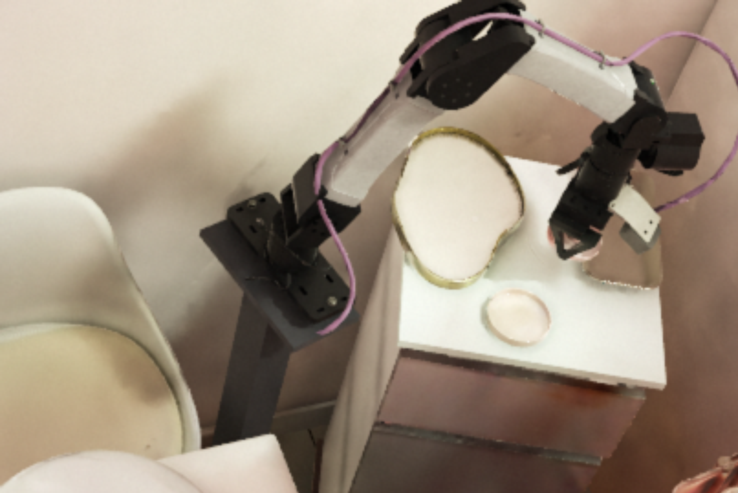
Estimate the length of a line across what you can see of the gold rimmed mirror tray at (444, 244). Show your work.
Physical size: about 17.3 cm
Edge pixels: (401, 170), (500, 241)
Size in the image = sqrt((500 - 401)^2 + (241 - 170)^2) = 122 px
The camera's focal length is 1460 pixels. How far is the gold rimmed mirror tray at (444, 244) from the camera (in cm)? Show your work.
Depth = focal length * physical size / size in the image = 1460 * 17.3 / 122 = 207.0 cm
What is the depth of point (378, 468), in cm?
211.8
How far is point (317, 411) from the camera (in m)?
2.727
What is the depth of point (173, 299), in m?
2.280
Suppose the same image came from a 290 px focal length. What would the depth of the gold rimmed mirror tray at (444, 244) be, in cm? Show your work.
Depth = focal length * physical size / size in the image = 290 * 17.3 / 122 = 41.1 cm
